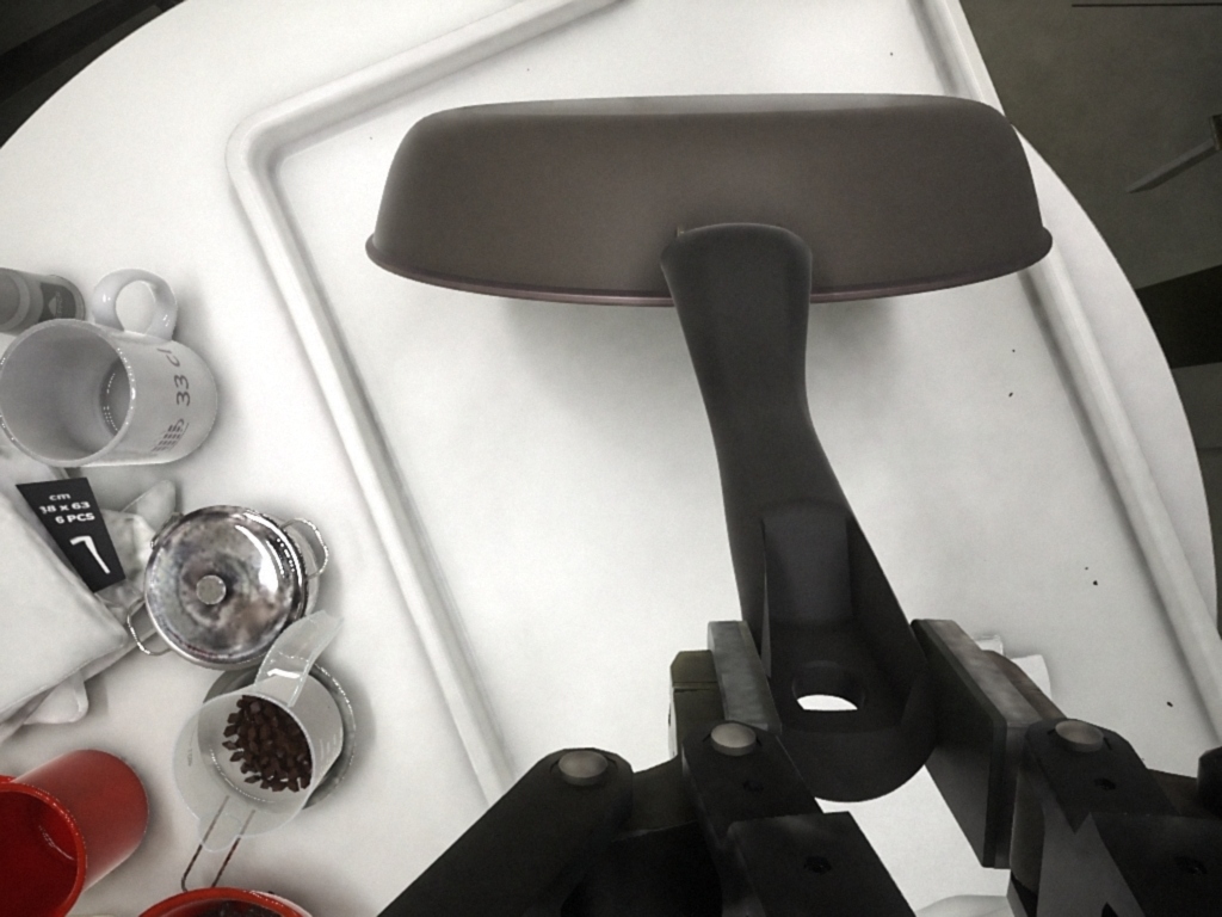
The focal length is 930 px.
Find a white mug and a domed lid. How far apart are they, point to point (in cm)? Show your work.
White mug: pixel (134, 414), depth ≈ 51.4 cm
Domed lid: pixel (198, 603), depth ≈ 56.0 cm
Offset in the image plane ≈ 11.2 cm
Depth offset = 56.0 − 51.4 = 4.6 cm
Distance = √(offset in the image plane² + depth offset²) = √(11.2² + 4.6²) = 12.1 cm
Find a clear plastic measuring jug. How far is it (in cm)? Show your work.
Position in the image: (228, 795)
Edge pixels: (236, 690), (318, 782)
Apparent span = √((318 − 236)² + (782 − 690)²) = 123 px
Actual span ≈ 7.0 cm
Depth = focal length × actual span ÷ apparent span = 930 × 7.0 ÷ 123 = 52.9 cm
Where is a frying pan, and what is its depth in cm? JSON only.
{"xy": [769, 203], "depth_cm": 30.5}
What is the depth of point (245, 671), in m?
0.588
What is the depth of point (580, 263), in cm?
31.5
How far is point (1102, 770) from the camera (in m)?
0.107
